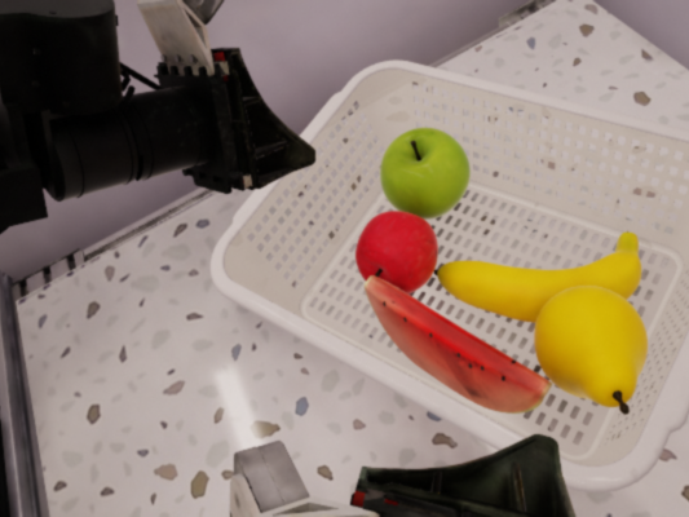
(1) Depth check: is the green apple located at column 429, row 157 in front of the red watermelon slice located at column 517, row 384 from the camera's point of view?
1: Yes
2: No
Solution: 2
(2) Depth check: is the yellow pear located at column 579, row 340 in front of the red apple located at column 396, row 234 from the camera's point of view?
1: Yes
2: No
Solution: 1
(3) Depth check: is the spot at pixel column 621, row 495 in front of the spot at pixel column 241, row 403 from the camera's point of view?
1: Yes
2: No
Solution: 1
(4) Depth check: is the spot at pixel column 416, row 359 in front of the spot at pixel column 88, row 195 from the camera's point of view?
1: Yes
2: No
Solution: 1
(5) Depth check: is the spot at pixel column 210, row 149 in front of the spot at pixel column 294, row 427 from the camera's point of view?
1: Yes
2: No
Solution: 1
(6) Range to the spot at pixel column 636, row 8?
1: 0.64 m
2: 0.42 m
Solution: 1
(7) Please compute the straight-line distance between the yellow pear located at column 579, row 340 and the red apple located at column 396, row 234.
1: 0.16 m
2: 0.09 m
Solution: 1
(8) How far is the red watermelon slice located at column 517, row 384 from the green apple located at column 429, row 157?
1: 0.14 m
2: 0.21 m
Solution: 2
